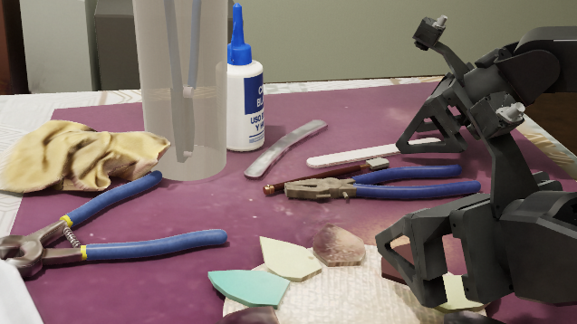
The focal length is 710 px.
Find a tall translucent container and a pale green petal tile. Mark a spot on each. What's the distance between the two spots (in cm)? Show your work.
Tall translucent container: at (172, 23), depth ≈ 70.9 cm
Pale green petal tile: at (302, 270), depth ≈ 60.0 cm
Difference across the image ≈ 24.6 cm
Depth difference = 70.9 - 60.0 = 10.9 cm
Total distance = √(difference across the image² + depth difference²) = √(24.6² + 10.9²) = 26.9 cm
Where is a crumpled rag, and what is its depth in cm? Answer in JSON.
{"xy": [72, 159], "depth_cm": 75.8}
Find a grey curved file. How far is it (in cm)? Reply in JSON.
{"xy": [260, 163], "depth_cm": 80.5}
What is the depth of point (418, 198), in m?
0.740
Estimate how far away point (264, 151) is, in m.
0.834
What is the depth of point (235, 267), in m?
0.627
